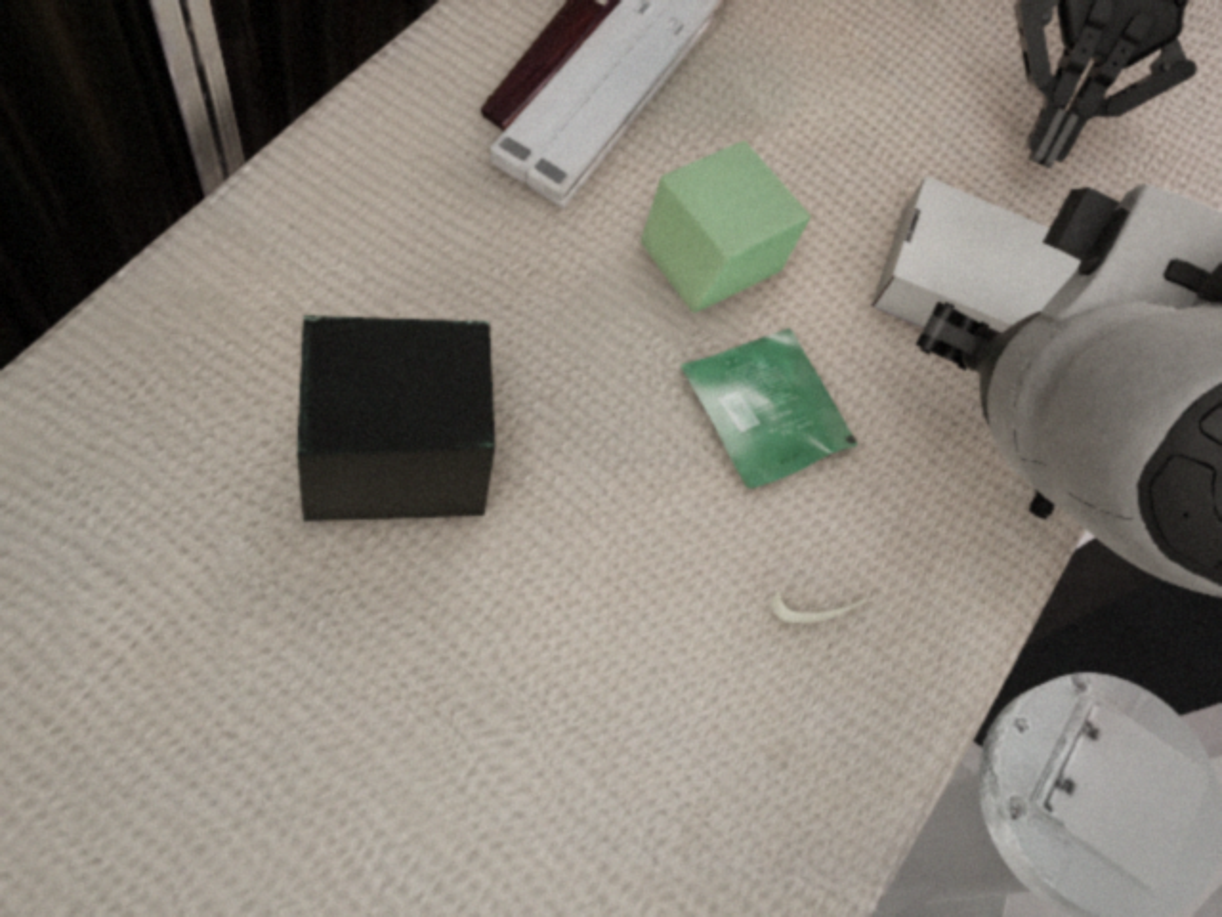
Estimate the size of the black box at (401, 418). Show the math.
Physical size ~ 10.1 cm
Edges: (297, 418), (494, 418)
Size in the image = 494 - 297 = 197 px
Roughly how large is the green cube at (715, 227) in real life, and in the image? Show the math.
Physical size ~ 9.9 cm
Edges: (659, 269), (780, 180)
Size in the image = sqrt((780 - 659)**2 + (269 - 180)**2) = 150 px
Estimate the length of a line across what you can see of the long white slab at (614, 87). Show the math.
Physical size ~ 6.5 cm
Edges: (572, 54), (643, 110)
Size in the image = sqrt((643 - 572)**2 + (110 - 54)**2) = 90 px
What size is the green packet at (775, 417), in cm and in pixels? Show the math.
Physical size ~ 9.5 cm
Edges: (737, 346), (803, 468)
Size in the image = sqrt((803 - 737)**2 + (468 - 346)**2) = 139 px
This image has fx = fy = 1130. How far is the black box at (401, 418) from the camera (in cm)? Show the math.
Depth = focal length * physical size / size in the image = 1130 * 10.1 / 197 = 57.9 cm
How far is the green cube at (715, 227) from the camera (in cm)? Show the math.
Depth = focal length * physical size / size in the image = 1130 * 9.9 / 150 = 74.6 cm
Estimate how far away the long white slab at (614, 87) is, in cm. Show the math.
Depth = focal length * physical size / size in the image = 1130 * 6.5 / 90 = 81.6 cm
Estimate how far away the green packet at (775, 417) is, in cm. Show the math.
Depth = focal length * physical size / size in the image = 1130 * 9.5 / 139 = 77.2 cm
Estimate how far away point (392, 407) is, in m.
0.592
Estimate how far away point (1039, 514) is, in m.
0.481
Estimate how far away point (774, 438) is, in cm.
72.6
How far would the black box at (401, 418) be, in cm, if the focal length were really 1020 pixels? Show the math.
Depth = focal length * physical size / size in the image = 1020 * 10.1 / 197 = 52.3 cm
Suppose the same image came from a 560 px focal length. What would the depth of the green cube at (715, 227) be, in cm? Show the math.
Depth = focal length * physical size / size in the image = 560 * 9.9 / 150 = 37.0 cm
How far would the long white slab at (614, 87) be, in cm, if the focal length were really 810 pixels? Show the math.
Depth = focal length * physical size / size in the image = 810 * 6.5 / 90 = 58.5 cm
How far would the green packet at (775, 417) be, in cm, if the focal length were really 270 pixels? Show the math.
Depth = focal length * physical size / size in the image = 270 * 9.5 / 139 = 18.5 cm
